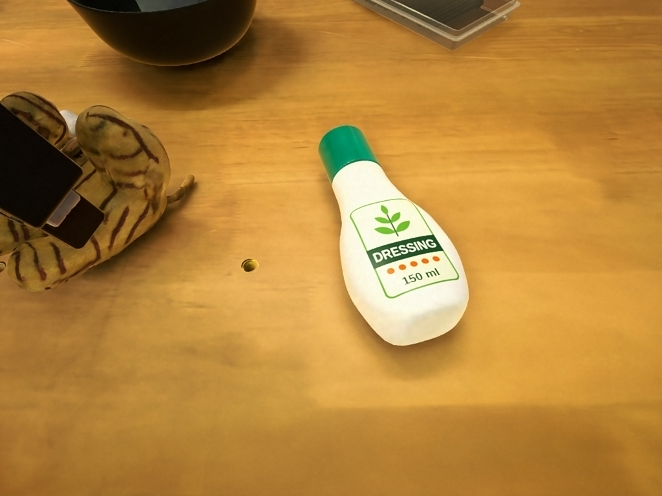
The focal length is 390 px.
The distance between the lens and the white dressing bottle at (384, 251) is 199 mm.
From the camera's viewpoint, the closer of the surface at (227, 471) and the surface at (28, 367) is the surface at (227, 471).
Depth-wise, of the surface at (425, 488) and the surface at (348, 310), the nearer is the surface at (425, 488).
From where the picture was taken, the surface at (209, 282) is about 240 mm away.
